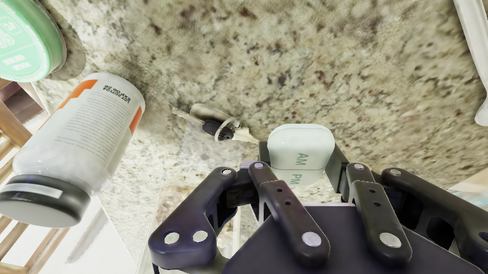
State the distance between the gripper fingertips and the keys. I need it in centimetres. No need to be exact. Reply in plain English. The Euclidean distance from the gripper fingertips to the keys is 8 centimetres.
